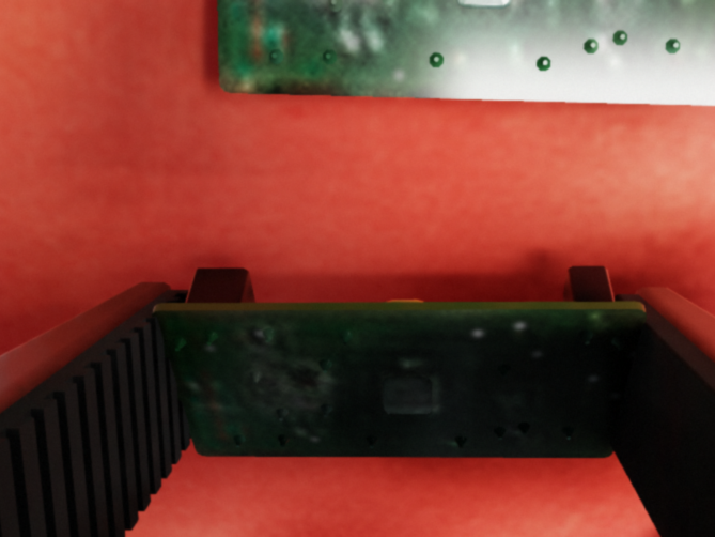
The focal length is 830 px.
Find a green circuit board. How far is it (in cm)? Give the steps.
Location: (286, 390)
Endpoints: (170, 362), (632, 362)
Apparent size = 632 - 170 = 462 px
True size ≈ 5.6 cm
Distance = focal length · true size / apparent size = 830 · 5.6 / 462 = 10.1 cm
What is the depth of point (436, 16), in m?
0.092
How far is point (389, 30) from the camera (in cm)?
9.3
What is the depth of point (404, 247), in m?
0.122
